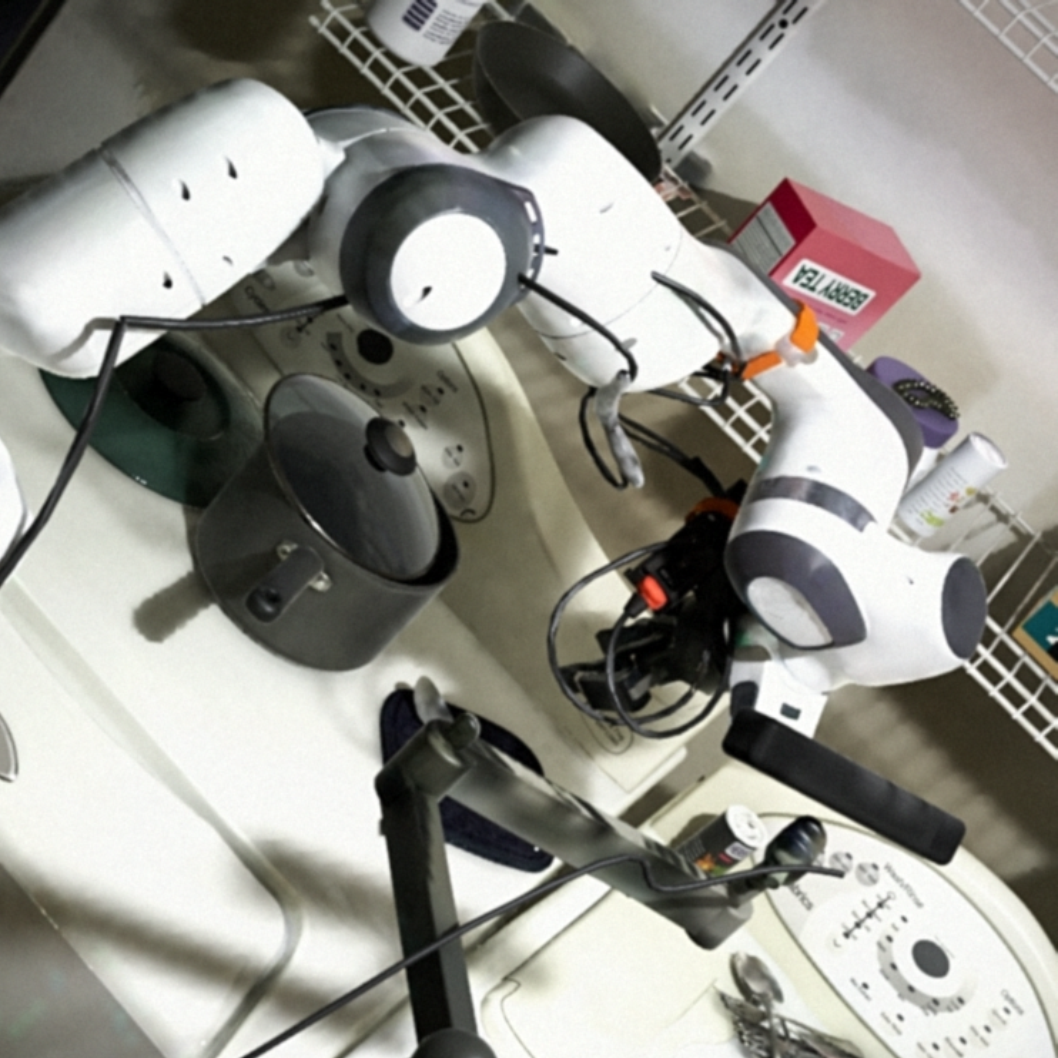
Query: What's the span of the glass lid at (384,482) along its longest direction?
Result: 0.19 m
